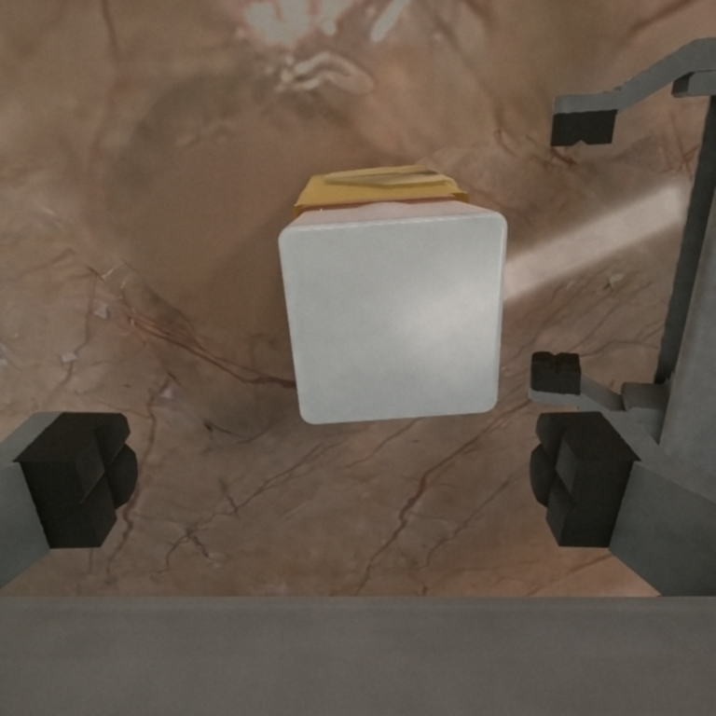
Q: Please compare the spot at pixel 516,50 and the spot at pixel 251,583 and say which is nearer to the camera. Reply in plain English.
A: Pretty sure it's the spot at pixel 516,50.
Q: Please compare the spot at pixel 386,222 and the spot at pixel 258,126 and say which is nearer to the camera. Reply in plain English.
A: Pretty sure it's the spot at pixel 386,222.
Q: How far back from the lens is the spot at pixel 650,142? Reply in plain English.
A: Looks like 246 millimetres.
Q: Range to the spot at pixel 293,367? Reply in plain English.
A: Looks like 291 millimetres.
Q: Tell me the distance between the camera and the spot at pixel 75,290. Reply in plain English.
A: About 268 millimetres.
